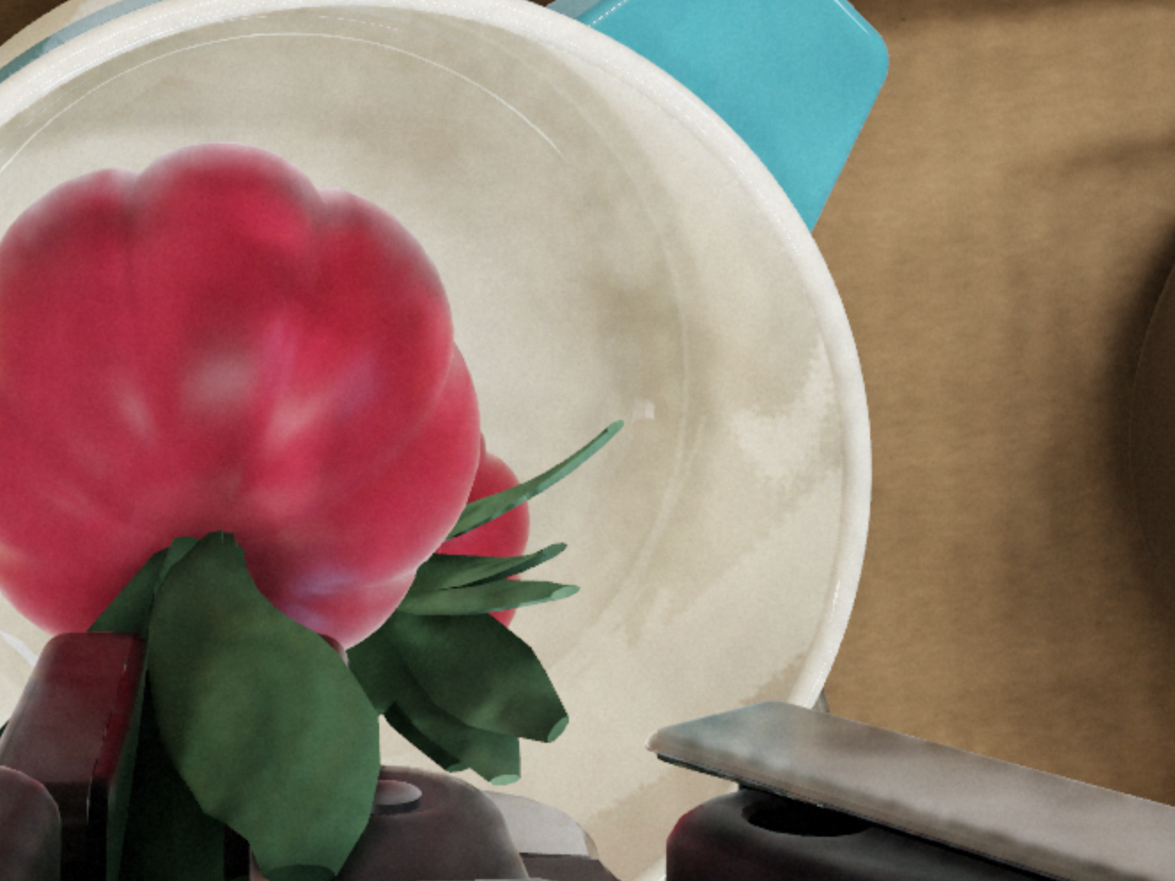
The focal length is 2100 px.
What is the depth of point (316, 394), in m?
0.144
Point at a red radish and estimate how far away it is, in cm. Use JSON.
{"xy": [165, 364], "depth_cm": 14.3}
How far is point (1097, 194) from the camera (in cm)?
29.3
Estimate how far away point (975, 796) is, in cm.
8.5
